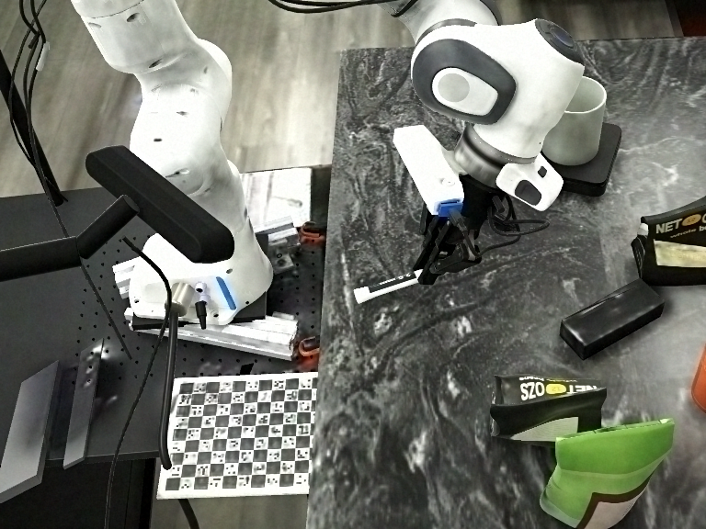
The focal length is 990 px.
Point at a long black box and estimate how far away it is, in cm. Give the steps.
Position in the image: (582, 339)
Edges: (566, 343), (656, 292)
Apparent span = √((656 − 566)² + (343 − 292)²) = 103 px
True span ≈ 12.9 cm
Distance from the camera = focal length × true span ÷ apparent span = 990 × 12.9 ÷ 103 = 124.0 cm
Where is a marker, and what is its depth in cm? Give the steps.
Position in the image: (406, 278)
Edges: (355, 296), (418, 277)
Apparent span = √((418 − 355)² + (296 − 277)²) = 66 px
True span ≈ 8.3 cm
Distance from the camera = focal length × true span ÷ apparent span = 990 × 8.3 ÷ 66 = 124.5 cm
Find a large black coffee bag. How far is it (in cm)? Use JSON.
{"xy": [581, 402], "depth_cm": 96.4}
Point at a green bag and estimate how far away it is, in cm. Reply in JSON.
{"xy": [582, 471], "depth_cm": 92.8}
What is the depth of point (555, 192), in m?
1.128
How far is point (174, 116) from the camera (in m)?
1.224
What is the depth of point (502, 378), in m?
1.035
